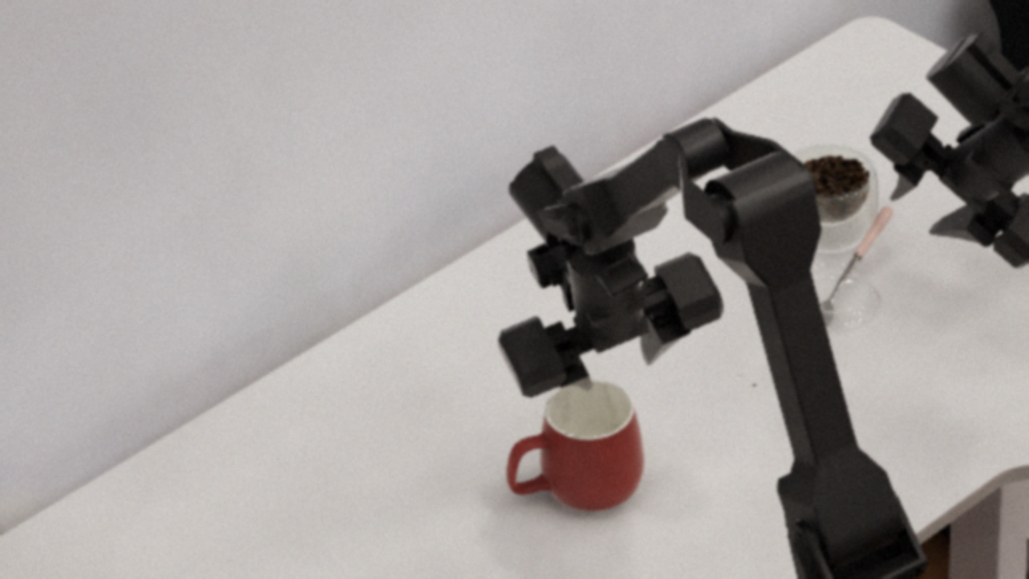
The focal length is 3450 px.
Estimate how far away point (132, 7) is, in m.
2.92
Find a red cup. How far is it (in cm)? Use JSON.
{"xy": [606, 435], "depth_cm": 299.1}
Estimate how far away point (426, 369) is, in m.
3.22
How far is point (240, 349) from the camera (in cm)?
320.7
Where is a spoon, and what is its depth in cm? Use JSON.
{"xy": [869, 238], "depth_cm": 326.3}
